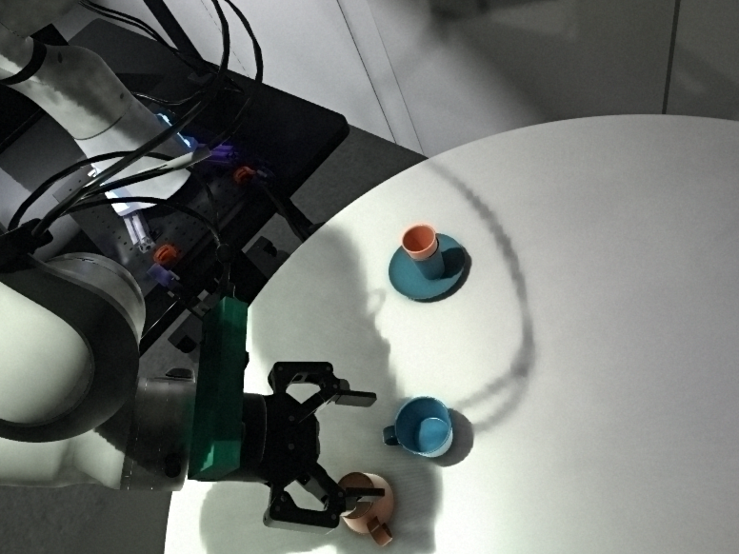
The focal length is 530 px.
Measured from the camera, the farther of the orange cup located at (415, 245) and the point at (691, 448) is the orange cup located at (415, 245).
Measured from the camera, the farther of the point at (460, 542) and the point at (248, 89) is the point at (248, 89).
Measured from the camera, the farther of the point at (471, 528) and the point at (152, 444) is the point at (471, 528).
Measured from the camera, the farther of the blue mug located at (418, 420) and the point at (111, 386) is the blue mug located at (418, 420).
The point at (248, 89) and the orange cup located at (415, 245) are 25.3 inches apart.
